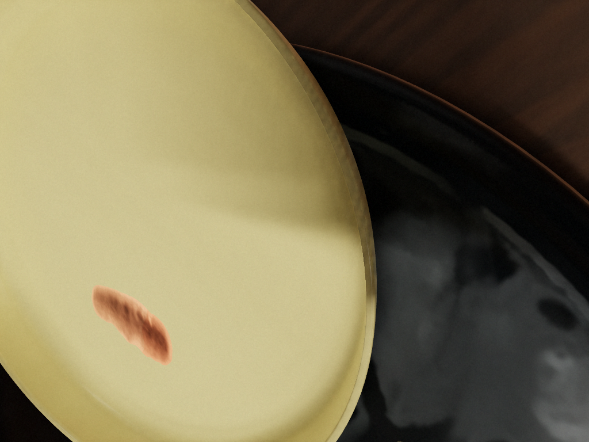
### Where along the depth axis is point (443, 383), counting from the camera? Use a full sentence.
From the lens, point (443, 383) is about 16.1 cm away.

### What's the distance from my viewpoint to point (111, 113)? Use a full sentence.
The range from the camera to point (111, 113) is 18.3 cm.

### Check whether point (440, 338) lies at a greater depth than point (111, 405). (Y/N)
N

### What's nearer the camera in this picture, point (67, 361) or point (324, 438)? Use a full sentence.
Weighing point (67, 361) against point (324, 438) for camera distance, the nearer is point (324, 438).

